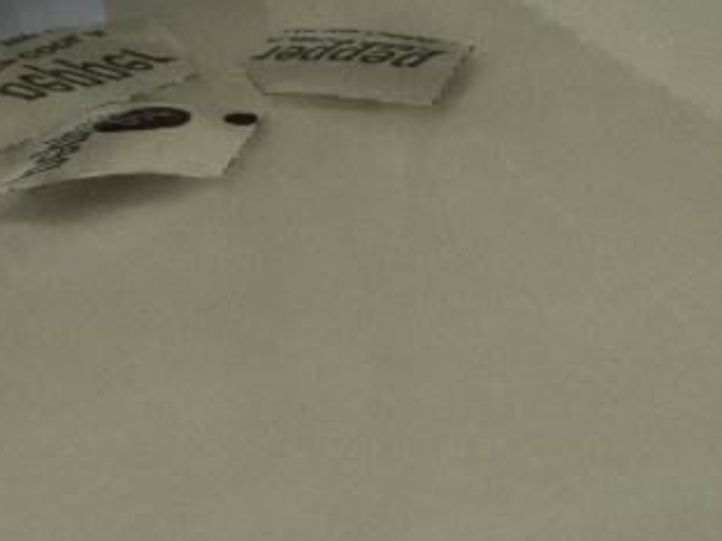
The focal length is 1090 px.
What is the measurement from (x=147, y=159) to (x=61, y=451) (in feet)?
0.13

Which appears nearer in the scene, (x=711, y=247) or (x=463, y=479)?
(x=463, y=479)

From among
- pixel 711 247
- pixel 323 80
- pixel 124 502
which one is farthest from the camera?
pixel 323 80

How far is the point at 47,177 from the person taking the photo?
4.06 inches

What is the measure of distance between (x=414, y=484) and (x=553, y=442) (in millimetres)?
11

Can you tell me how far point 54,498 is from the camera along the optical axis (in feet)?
0.25

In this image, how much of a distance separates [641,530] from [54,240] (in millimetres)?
60

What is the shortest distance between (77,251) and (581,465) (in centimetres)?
5.1

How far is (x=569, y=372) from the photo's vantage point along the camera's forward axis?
0.284ft

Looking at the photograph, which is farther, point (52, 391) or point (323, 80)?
point (323, 80)

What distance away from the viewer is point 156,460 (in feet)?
0.26

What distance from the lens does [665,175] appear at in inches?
4.48

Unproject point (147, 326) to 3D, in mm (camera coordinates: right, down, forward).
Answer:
(-18, 5, 92)

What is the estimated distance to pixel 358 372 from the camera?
0.09 meters

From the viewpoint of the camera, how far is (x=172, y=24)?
0.506 feet

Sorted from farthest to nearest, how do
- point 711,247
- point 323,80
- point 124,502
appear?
point 323,80
point 711,247
point 124,502

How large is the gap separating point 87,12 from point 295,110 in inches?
1.93

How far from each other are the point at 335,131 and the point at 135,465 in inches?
2.21

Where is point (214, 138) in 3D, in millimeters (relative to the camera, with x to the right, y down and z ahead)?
(-16, -14, 118)

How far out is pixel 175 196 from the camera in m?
0.11

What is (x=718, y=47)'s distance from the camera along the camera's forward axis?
0.14 metres

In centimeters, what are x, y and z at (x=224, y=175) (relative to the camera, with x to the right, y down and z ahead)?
(-1.5, -1.0, 11.5)
